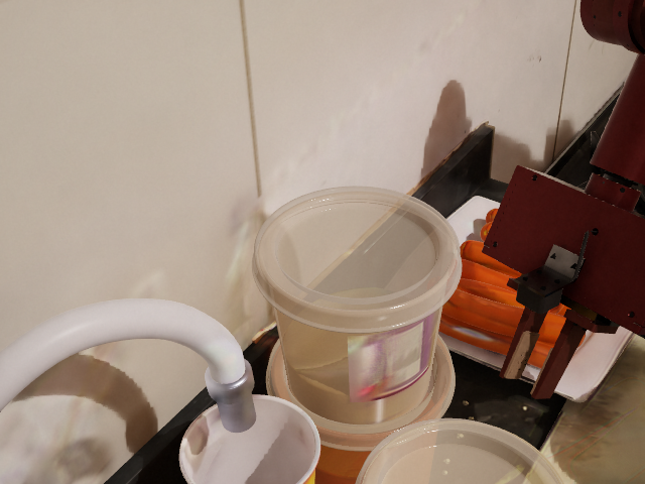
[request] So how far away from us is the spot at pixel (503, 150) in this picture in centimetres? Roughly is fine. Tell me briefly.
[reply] Somewhere near 108 cm.
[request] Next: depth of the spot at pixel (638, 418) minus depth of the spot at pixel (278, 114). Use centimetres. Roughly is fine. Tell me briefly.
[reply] About 10 cm further away.
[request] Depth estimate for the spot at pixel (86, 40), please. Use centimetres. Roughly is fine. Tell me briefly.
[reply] 48 cm or so.
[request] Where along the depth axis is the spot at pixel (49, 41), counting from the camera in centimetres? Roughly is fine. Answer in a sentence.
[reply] The depth is 46 cm.
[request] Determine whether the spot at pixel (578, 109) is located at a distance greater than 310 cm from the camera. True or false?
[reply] false
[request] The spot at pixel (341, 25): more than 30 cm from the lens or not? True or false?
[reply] true
